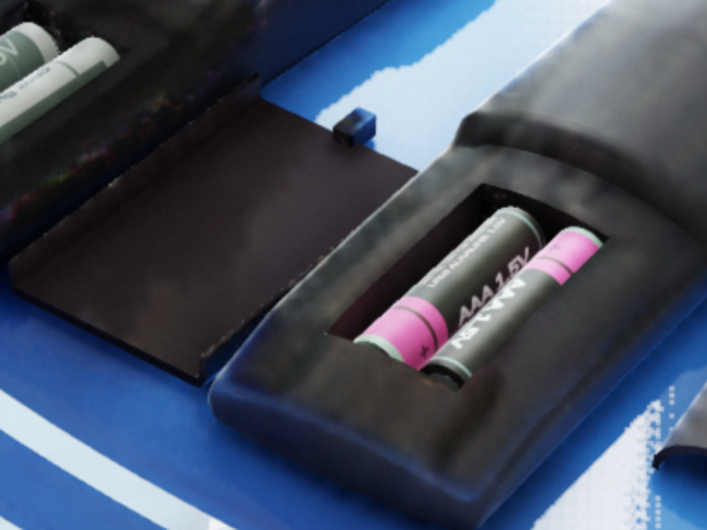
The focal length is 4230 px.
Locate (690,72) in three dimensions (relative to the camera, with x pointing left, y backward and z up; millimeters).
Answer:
(-56, -704, 32)

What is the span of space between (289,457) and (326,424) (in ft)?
0.036

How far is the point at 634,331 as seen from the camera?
0.665m

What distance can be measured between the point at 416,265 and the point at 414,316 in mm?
19

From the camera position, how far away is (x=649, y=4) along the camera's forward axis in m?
0.725

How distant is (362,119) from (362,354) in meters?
0.077

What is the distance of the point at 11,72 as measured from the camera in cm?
70.9

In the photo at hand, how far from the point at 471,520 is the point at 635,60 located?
0.347 feet

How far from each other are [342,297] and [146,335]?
3.3cm

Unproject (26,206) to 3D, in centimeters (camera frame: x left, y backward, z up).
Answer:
(5.3, -68.5, 0.9)

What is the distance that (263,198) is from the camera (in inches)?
27.63

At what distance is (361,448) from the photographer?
0.638 metres

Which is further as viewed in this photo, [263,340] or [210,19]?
[210,19]

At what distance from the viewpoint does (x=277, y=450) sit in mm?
649

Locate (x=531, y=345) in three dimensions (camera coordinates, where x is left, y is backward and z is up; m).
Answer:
(-0.027, -0.654, -0.012)

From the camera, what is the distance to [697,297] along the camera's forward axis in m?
0.681

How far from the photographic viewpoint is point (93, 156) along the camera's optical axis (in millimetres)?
695

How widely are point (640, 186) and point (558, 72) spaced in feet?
0.109

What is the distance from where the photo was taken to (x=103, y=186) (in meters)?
0.700

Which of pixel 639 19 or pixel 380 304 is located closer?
pixel 380 304
